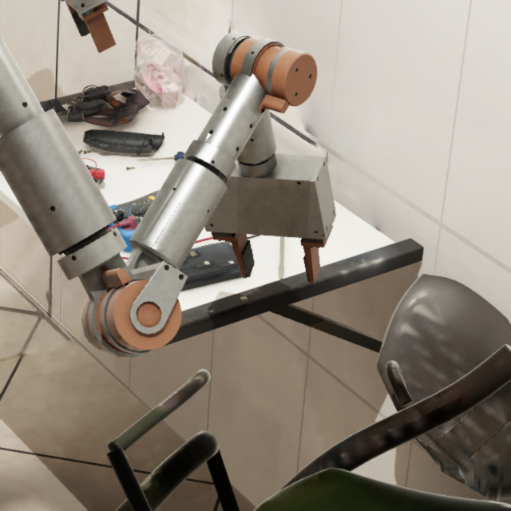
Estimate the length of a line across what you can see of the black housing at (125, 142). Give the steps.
Actual size ≈ 11.3 cm
Opposite edges: (83, 140), (161, 144)
Size in the image = √((161 − 83)² + (144 − 140)²) = 78 px
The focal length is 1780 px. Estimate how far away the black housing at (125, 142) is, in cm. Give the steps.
Depth = focal length × actual size / size in the image = 1780 × 11.3 / 78 = 257.9 cm
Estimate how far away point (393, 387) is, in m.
2.182
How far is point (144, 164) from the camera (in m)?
2.483
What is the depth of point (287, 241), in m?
2.324
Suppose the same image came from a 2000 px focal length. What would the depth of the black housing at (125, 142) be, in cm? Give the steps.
Depth = focal length × actual size / size in the image = 2000 × 11.3 / 78 = 289.7 cm
